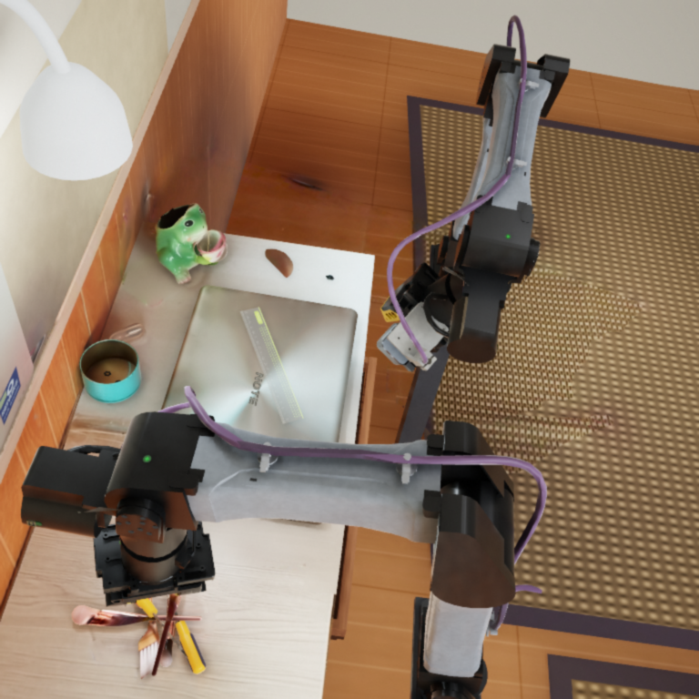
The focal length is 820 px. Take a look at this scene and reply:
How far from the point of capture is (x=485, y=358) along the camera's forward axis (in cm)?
95.1

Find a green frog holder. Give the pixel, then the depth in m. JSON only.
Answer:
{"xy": [184, 223], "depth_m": 1.240}

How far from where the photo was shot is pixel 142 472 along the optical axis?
1.911 ft

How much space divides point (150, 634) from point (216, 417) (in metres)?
0.295

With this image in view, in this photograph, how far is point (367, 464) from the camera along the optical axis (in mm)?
583

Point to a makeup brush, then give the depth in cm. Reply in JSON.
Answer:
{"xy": [174, 605], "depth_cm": 94.0}

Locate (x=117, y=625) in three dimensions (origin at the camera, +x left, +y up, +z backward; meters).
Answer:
(0.265, -0.316, -0.936)

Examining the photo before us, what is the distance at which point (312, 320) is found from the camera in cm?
123.5

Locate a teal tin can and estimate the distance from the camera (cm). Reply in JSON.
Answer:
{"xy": [104, 361], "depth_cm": 117.0}

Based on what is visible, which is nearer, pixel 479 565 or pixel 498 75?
pixel 479 565

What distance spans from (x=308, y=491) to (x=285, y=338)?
25.45 inches

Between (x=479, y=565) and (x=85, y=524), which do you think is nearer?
(x=479, y=565)

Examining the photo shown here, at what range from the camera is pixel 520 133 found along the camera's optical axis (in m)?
0.927

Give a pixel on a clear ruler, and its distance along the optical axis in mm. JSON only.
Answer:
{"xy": [293, 412], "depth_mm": 1126}

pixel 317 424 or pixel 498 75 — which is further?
pixel 317 424

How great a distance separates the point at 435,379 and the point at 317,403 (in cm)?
38.7

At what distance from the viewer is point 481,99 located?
102.9 centimetres

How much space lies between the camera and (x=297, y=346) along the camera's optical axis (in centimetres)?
120.1

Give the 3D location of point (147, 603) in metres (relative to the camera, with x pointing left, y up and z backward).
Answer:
(0.232, -0.293, -0.940)

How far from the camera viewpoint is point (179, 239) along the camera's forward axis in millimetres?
1250

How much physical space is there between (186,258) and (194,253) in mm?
15
